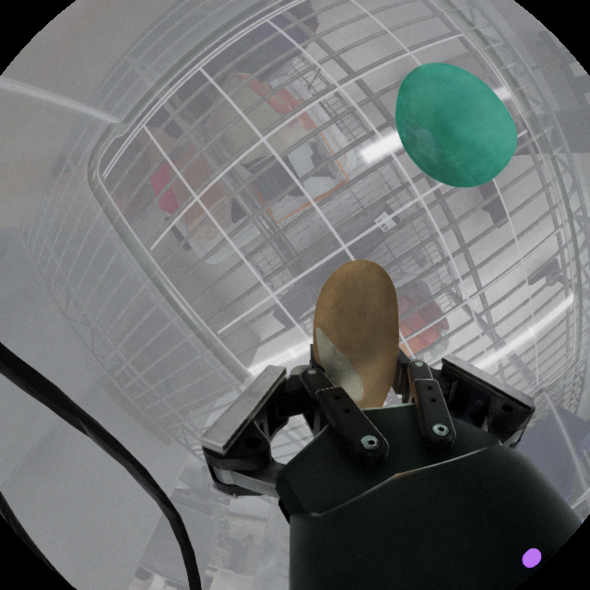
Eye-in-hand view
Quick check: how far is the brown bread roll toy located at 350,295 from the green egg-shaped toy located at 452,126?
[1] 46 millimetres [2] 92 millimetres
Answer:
2
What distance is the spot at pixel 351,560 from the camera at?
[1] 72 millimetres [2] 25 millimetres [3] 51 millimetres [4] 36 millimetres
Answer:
2
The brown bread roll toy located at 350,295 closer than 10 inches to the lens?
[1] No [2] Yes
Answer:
2
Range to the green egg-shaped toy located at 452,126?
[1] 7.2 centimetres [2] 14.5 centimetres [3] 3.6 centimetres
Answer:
1
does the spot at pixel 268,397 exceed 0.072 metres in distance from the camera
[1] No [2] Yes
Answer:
2
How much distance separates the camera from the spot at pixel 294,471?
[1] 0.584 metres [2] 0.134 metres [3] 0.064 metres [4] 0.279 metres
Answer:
3
